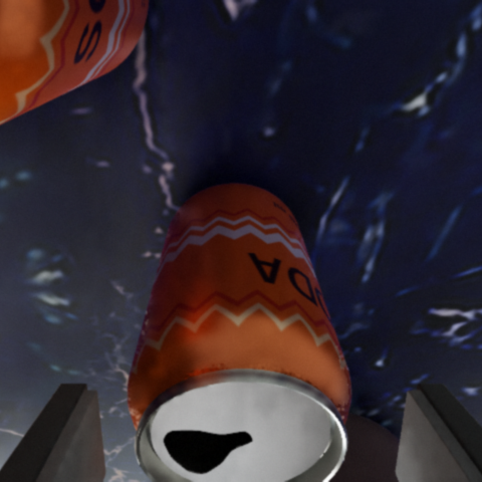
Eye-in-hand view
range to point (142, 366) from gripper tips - 3.3 centimetres
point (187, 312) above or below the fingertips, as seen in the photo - above
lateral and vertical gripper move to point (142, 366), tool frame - left: 2.9 centimetres and up: 1.5 centimetres
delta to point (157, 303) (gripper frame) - left: 2.8 centimetres, up: 2.4 centimetres and forward: 2.7 centimetres
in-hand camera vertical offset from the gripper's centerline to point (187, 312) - up: 2.9 centimetres
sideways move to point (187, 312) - left: 1.7 centimetres
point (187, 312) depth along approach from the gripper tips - 1.1 centimetres
